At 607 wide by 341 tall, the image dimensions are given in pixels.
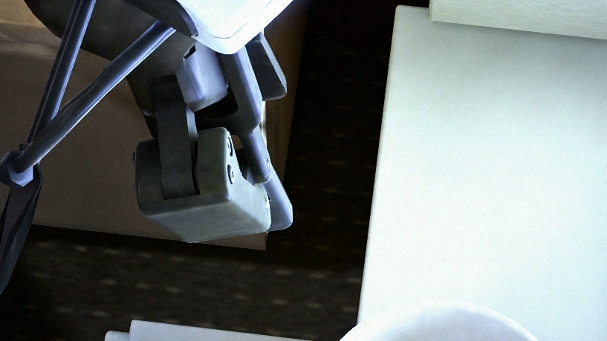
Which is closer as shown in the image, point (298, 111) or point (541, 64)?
point (541, 64)

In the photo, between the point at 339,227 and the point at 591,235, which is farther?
the point at 339,227

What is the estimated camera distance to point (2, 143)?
63.95 inches

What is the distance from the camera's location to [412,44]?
1.011 metres

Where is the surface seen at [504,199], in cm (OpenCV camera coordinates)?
(8.3, 1.2, 97.7)

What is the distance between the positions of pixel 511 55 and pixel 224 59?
33.2 cm

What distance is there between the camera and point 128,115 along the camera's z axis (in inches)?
61.60

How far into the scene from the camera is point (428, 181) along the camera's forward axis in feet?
3.217

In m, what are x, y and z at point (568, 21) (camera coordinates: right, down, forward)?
(0.113, -0.064, 1.004)

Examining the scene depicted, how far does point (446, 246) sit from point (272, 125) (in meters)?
0.635

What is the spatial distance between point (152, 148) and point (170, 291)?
3.701ft

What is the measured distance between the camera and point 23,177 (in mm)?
615

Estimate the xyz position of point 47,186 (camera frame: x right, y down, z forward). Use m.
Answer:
(-0.182, 0.011, 1.674)

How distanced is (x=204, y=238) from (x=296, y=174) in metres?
1.130

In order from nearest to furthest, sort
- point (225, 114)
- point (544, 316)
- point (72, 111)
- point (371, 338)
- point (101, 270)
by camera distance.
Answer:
point (72, 111) < point (225, 114) < point (371, 338) < point (544, 316) < point (101, 270)

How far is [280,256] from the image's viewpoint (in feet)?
5.955

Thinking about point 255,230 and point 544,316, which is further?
point 544,316

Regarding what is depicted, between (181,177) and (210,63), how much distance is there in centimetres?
3.8

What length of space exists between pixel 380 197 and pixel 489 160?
0.162 feet

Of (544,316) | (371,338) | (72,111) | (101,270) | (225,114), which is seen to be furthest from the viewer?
(101,270)

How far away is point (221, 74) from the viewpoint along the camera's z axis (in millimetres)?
701

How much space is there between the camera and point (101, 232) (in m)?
1.826

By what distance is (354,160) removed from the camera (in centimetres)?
185.4
